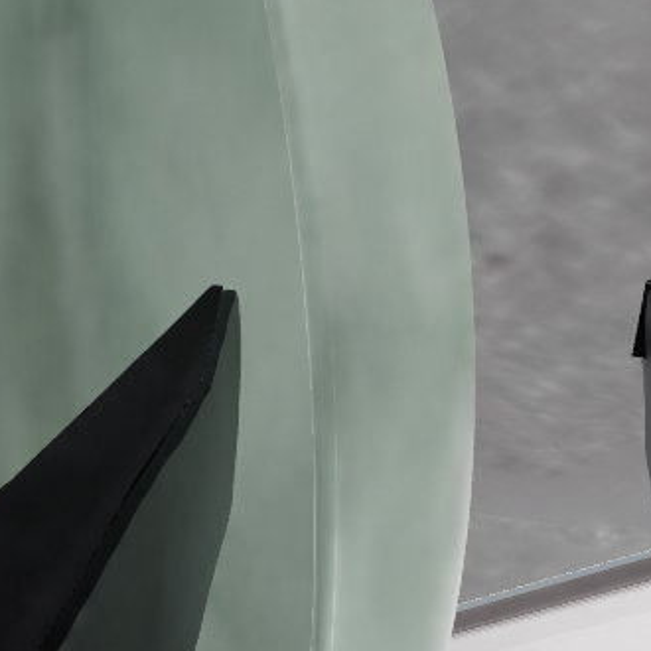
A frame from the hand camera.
the point at (259, 602) vs the point at (638, 296) closest: The point at (259, 602).
the point at (73, 64)/the point at (535, 269) farther from lens: The point at (535, 269).
est. distance the point at (638, 296) to the point at (389, 216): 22.2 cm.
closer one (the point at (389, 216), the point at (521, 484)): The point at (389, 216).
the point at (596, 107) camera range: 28.0 cm.
true distance the point at (259, 602) to the point at (535, 269): 14.0 cm.
